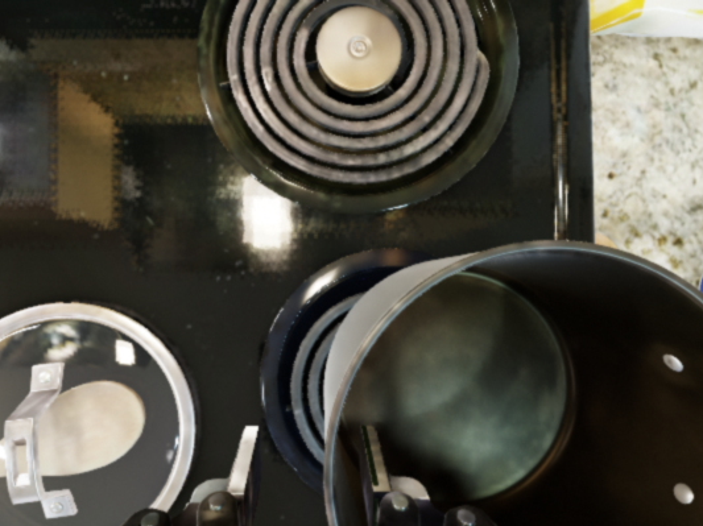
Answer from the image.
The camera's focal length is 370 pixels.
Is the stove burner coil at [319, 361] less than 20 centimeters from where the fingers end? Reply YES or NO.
YES.
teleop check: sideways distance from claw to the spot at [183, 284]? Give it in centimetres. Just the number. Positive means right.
-9.4
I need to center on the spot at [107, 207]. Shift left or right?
left
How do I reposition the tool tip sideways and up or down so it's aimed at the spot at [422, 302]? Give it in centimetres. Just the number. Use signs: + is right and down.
(+7.4, -3.6)
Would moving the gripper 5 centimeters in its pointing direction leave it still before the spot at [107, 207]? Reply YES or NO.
YES.
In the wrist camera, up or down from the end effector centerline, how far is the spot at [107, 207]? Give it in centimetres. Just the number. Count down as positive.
-9.8
